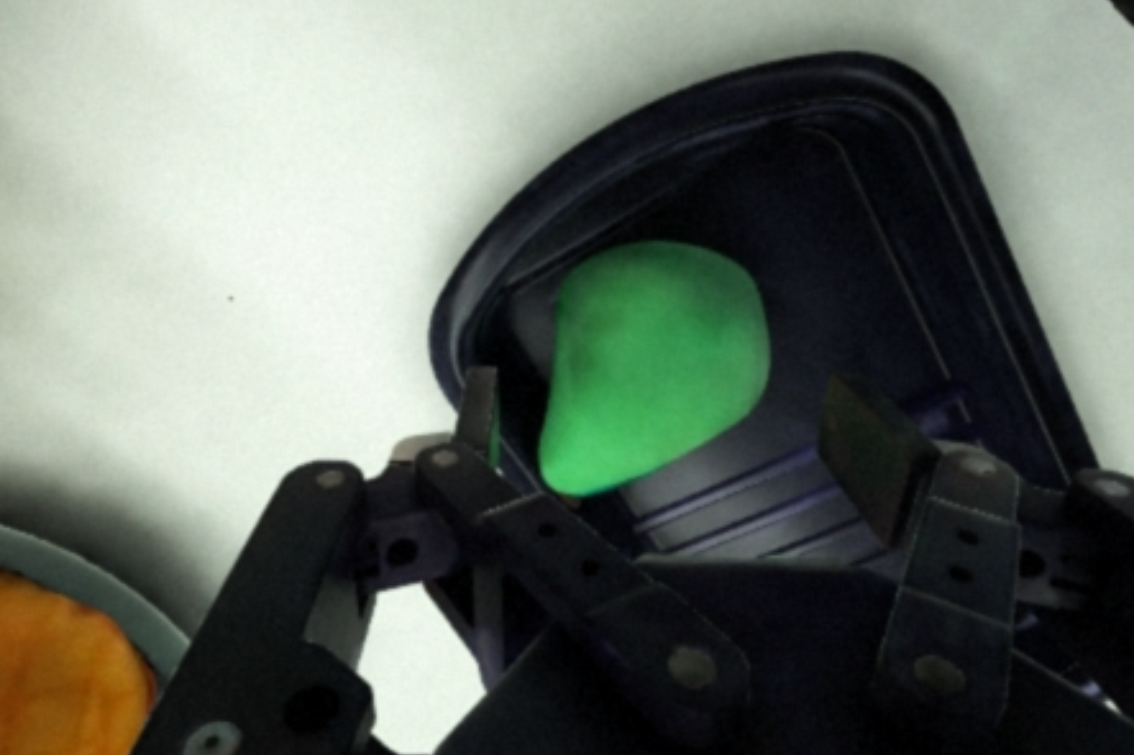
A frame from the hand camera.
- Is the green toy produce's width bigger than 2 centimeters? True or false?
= True
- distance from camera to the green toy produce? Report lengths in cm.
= 16.8
